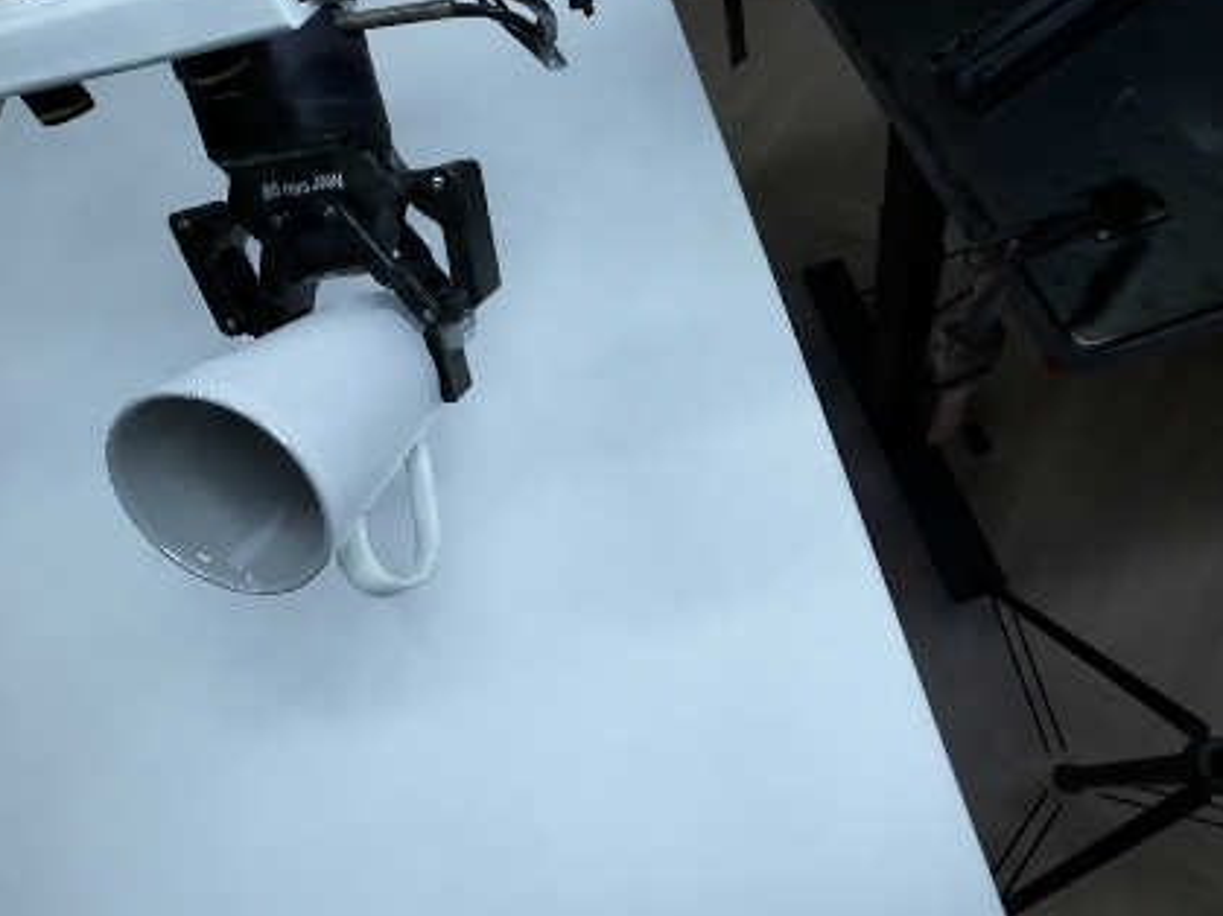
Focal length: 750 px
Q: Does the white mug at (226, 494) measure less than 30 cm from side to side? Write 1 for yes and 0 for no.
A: 1
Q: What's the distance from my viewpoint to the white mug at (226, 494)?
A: 30.2 cm
